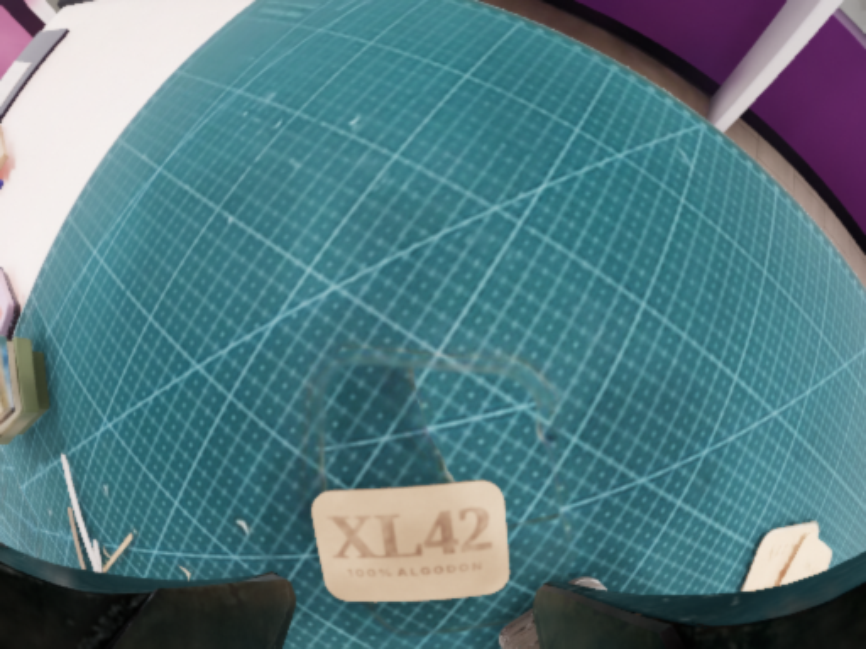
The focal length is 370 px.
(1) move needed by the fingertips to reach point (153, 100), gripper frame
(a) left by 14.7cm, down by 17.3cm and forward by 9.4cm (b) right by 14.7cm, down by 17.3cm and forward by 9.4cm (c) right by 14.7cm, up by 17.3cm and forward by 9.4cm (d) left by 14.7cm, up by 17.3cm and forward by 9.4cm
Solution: (d) left by 14.7cm, up by 17.3cm and forward by 9.4cm
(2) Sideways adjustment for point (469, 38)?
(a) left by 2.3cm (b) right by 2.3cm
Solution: (b) right by 2.3cm
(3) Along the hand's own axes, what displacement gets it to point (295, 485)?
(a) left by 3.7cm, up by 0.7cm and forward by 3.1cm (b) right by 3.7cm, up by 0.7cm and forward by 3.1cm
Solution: (a) left by 3.7cm, up by 0.7cm and forward by 3.1cm
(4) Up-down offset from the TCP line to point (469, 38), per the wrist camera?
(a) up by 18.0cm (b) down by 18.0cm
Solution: (a) up by 18.0cm
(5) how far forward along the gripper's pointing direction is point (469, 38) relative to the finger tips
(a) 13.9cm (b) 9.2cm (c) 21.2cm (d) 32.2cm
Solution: (b) 9.2cm
